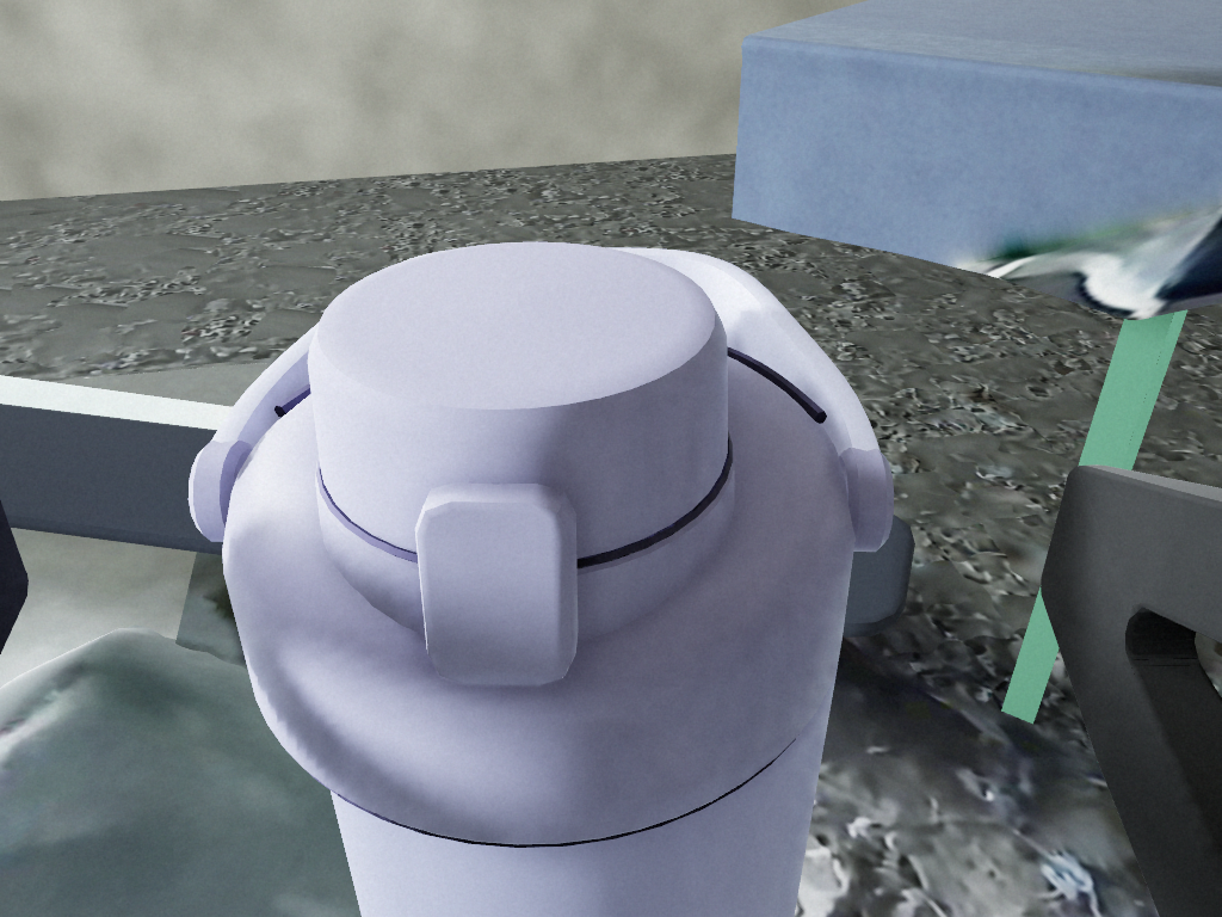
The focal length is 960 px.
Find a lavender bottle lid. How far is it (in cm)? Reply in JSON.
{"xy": [543, 549], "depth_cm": 7.1}
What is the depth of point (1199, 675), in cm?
7.7
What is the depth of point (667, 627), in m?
0.08
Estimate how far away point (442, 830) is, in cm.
8.8
